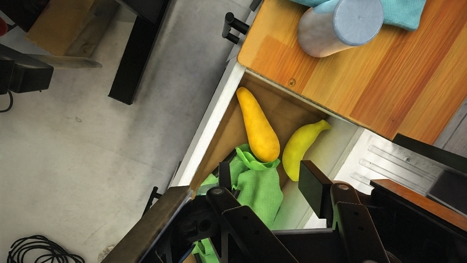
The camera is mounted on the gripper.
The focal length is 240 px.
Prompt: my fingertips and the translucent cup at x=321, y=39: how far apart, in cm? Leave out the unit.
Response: 12.1

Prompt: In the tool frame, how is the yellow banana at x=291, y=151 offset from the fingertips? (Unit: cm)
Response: right: 7.3, down: 4.8, forward: 16.4

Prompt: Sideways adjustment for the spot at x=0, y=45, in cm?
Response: left: 16.0

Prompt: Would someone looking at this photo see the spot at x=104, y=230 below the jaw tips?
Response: yes

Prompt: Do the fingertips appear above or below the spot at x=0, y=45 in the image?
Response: below

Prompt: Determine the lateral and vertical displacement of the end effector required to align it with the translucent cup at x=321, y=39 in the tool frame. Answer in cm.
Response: right: 5.6, up: 9.2

